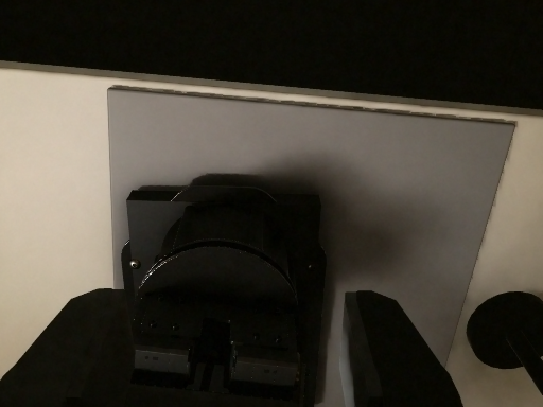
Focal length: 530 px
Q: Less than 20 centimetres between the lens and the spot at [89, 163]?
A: Nope.
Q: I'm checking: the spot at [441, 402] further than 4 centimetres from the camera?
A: Yep.
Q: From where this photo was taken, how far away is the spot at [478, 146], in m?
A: Approximately 0.37 metres.
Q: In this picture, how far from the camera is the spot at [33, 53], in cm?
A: Approximately 77 centimetres.
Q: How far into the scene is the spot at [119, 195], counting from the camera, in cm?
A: Approximately 38 centimetres.
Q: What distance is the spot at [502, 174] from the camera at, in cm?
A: Approximately 39 centimetres.
